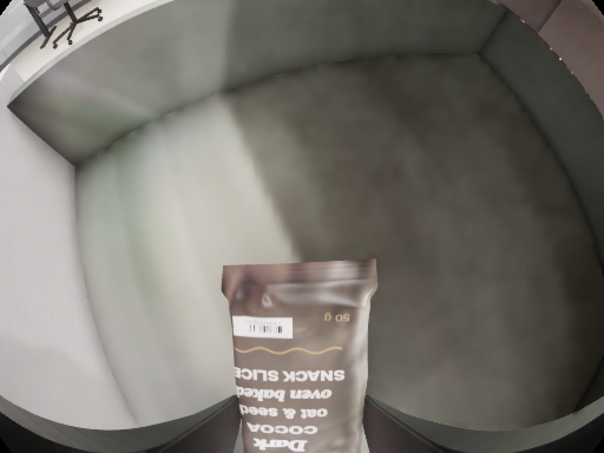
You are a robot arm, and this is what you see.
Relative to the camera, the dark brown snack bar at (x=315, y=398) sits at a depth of 9.0 centimeters.
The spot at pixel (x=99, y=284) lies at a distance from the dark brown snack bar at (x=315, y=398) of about 16.9 centimeters.
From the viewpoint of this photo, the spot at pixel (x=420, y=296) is 15.8 centimeters away.
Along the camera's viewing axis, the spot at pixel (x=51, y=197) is 12.8 centimeters out.
